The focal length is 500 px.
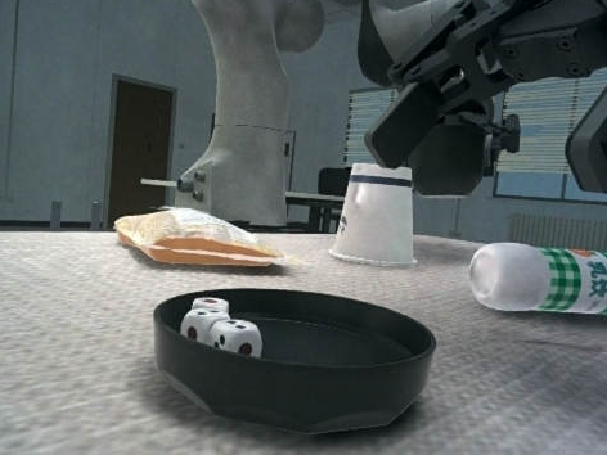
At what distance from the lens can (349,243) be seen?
1.446 ft

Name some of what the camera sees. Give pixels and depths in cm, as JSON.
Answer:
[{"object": "black round tray", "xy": [374, 375], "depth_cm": 11.5}]

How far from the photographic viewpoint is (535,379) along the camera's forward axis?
176 mm

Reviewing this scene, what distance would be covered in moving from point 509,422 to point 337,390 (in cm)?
5.7

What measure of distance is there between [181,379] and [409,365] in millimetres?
55

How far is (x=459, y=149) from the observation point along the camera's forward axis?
0.48 meters

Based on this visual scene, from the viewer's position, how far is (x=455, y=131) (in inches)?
18.83

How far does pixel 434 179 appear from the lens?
487 millimetres

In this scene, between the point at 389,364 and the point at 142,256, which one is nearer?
the point at 389,364

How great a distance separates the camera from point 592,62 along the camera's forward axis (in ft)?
0.64

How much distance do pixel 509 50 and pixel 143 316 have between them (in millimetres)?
190

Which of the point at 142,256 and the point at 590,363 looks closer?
the point at 590,363

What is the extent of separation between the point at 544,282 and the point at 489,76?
0.11 m

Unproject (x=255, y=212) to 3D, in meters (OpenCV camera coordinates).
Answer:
(-0.069, -0.021, 0.701)

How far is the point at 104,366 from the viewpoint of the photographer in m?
0.14

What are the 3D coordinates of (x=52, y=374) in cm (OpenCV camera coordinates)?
(-7.0, 4.1, 13.3)

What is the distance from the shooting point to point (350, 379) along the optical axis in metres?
0.11

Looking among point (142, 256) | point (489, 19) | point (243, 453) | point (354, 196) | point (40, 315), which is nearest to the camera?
point (243, 453)
